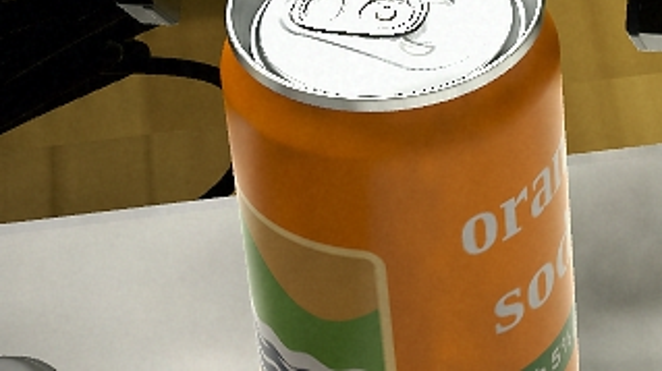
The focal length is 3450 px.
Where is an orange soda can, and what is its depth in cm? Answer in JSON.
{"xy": [428, 92], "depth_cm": 56.6}
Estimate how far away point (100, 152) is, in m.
2.092
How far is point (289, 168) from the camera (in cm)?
57.7
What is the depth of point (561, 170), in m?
0.601
